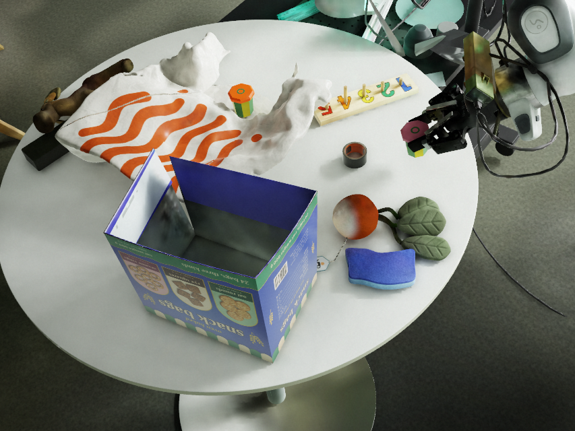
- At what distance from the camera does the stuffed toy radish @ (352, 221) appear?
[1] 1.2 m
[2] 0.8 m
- [1]
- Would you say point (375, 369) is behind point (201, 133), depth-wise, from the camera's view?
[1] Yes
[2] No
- [1]
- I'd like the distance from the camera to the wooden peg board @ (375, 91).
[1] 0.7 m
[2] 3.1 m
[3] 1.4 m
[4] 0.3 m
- [3]
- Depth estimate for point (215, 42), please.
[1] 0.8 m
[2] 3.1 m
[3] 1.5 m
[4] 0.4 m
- [3]
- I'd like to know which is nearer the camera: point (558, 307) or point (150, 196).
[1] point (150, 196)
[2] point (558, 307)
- [1]
